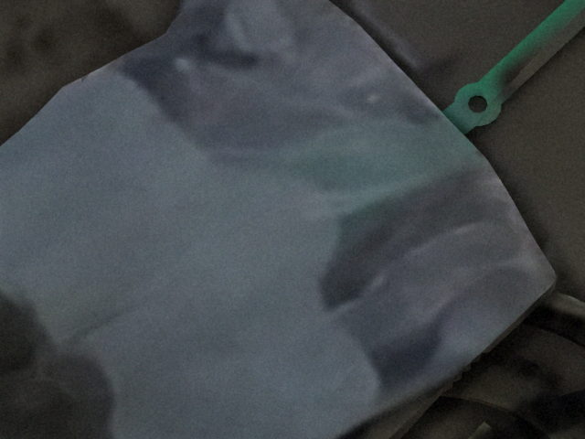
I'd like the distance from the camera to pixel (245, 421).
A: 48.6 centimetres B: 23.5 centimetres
A: 48.6 centimetres
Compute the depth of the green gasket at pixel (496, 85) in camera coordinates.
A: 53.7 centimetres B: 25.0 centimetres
A: 53.7 centimetres
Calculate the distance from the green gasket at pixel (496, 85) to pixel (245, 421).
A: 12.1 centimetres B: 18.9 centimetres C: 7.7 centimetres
A: 12.1 centimetres
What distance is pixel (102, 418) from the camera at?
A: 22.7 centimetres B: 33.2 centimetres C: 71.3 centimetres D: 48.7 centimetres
D: 48.7 centimetres
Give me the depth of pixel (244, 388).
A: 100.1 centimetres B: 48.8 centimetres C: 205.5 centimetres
B: 48.8 centimetres
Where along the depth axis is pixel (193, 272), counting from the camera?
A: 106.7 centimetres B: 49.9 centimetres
B: 49.9 centimetres
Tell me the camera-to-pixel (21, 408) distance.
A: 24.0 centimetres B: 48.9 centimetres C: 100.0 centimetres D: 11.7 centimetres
B: 48.9 centimetres
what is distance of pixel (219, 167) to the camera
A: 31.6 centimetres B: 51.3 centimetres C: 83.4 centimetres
B: 51.3 centimetres
